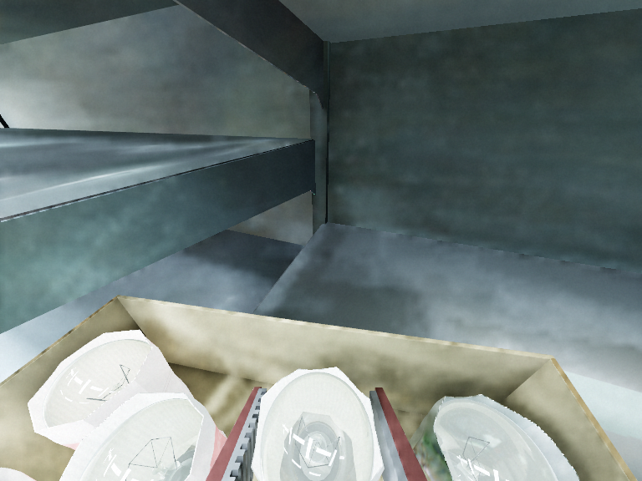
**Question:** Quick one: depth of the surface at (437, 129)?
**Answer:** 300 mm

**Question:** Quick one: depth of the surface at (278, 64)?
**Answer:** 201 mm

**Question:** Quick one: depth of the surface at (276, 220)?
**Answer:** 499 mm

